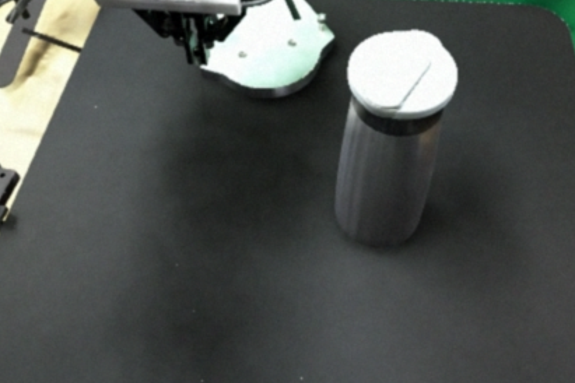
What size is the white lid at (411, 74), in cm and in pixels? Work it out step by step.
Actual span ≈ 8.6 cm
Endpoints: (348, 74), (457, 74)
Span in the image = 457 - 348 = 109 px
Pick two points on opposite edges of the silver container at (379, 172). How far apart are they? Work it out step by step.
Actual span ≈ 8.8 cm
Endpoints: (338, 166), (430, 181)
Span in the image = sqrt((430 - 338)^2 + (181 - 166)^2) = 93 px
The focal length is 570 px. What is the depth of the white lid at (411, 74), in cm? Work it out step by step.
Distance from the camera = focal length * actual span / span in the image = 570 * 8.6 / 109 = 45.0 cm
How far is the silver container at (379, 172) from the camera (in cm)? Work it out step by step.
Distance from the camera = focal length * actual span / span in the image = 570 * 8.8 / 93 = 53.9 cm
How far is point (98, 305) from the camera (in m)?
0.590
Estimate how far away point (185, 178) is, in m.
0.679
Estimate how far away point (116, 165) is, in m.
0.692
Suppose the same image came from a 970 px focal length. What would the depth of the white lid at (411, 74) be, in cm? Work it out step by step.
Distance from the camera = focal length * actual span / span in the image = 970 * 8.6 / 109 = 76.5 cm
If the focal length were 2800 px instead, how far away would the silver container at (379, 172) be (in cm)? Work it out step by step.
Distance from the camera = focal length * actual span / span in the image = 2800 * 8.8 / 93 = 264.9 cm
